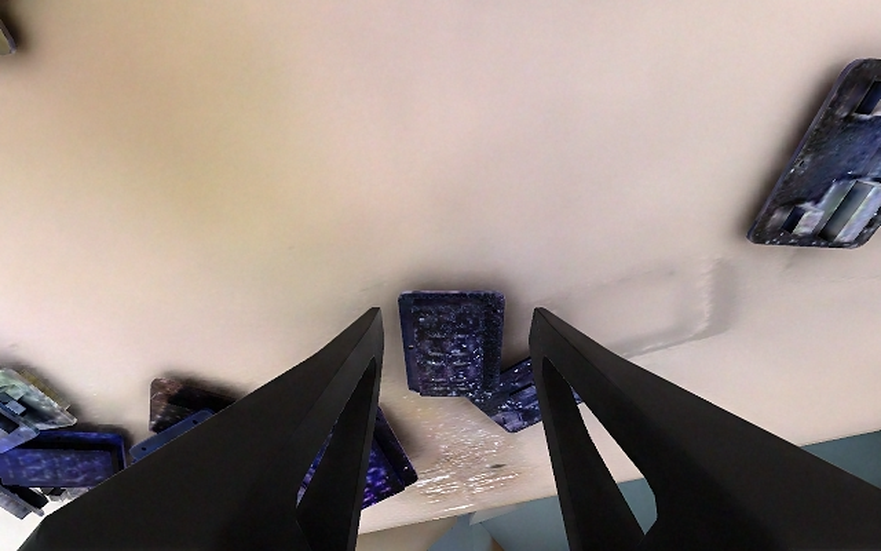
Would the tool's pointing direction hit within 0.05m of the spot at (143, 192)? no
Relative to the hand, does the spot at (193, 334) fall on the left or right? left
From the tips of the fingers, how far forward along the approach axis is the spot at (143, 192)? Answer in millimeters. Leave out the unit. 10
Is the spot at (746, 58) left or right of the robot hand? right
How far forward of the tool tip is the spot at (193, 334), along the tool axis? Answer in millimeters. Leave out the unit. 10
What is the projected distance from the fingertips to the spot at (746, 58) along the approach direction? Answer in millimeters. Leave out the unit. 9
